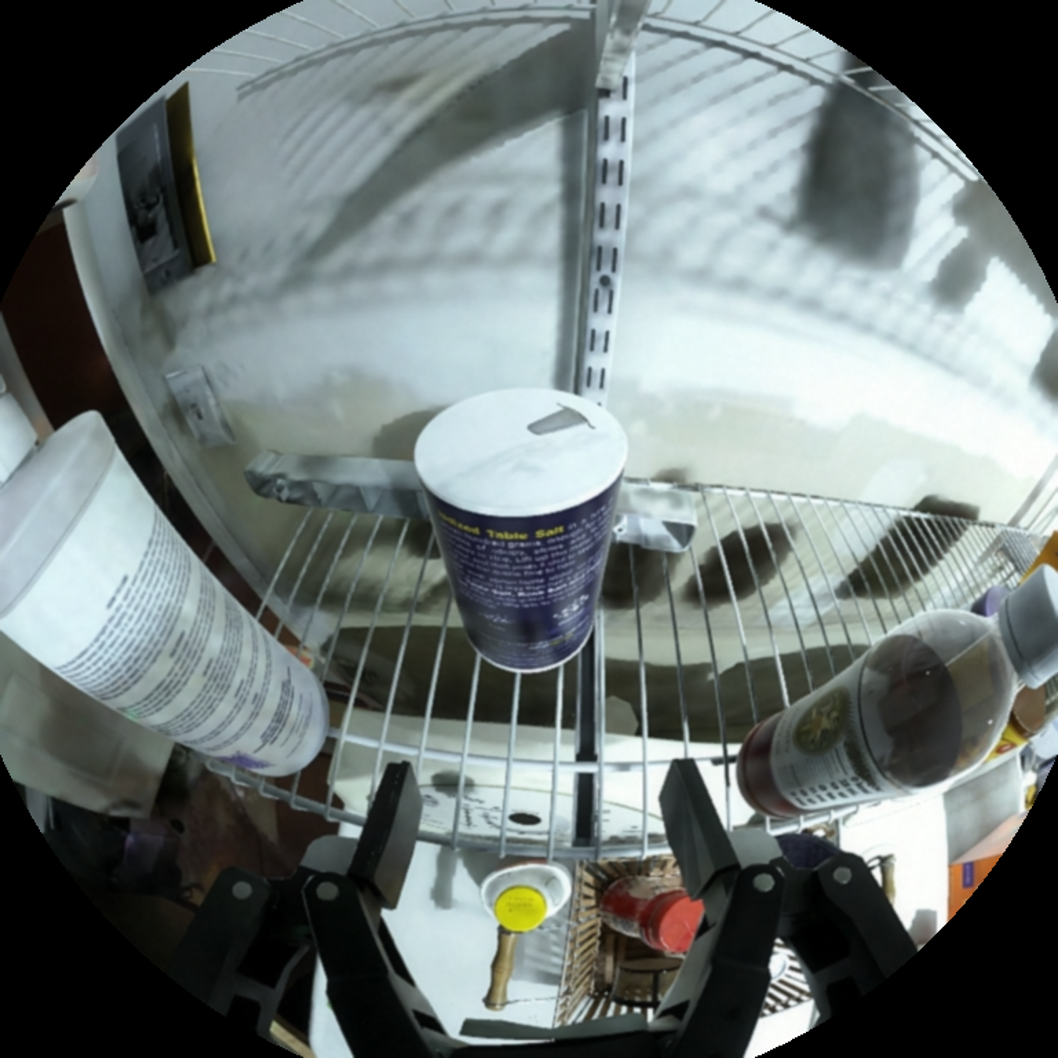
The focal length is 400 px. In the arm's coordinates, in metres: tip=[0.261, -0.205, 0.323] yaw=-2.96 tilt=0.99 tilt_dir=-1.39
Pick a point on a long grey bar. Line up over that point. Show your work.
Long grey bar: at (368, 492)
Where the gripper would land: (532, 802)
Gap right in the picture ≈ -0.136 m
Gap up in the picture ≈ 0.213 m
Picture right, in the arm's axes = (cos(yaw), sin(yaw)) = (cos(-2.96), sin(-2.96)) = (-0.984, -0.181)
Picture up, in the arm's axes = (-sin(yaw), cos(yaw)) = (0.181, -0.984)
Move = gap right × picture right + gap up × picture up = -0.136 × (-0.984, -0.181) + 0.213 × (0.181, -0.984) = (0.172, -0.185) m
Goal = tip + move = (0.261, -0.205) + (0.172, -0.185) = (0.433, -0.390) m
Length of the move = √(0.172² + (-0.185)²) = 0.253 m
Already lined up (within 0.02 m)? 0.253 ≥ 0.02, so no
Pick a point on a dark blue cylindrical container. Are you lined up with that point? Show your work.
Dark blue cylindrical container: at (561, 452)
Where the gripper would land: (532, 802)
Gap right in the picture ≈ 0.009 m
Gap up in the picture ≈ 0.104 m
Picture right, in the arm's axes = (cos(yaw), sin(yaw)) = (cos(-2.96), sin(-2.96)) = (-0.984, -0.181)
Picture up, in the arm's axes = (-sin(yaw), cos(yaw)) = (0.181, -0.984)
Move = gap right × picture right + gap up × picture up = 0.009 × (-0.984, -0.181) + 0.104 × (0.181, -0.984) = (0.010, -0.104) m
Goal = tip + move = (0.261, -0.205) + (0.010, -0.104) = (0.271, -0.309) m
Length of the move = √(0.010² + (-0.104)²) = 0.104 m
Lined up (within 0.02 m)? 0.104 ≥ 0.02, so no
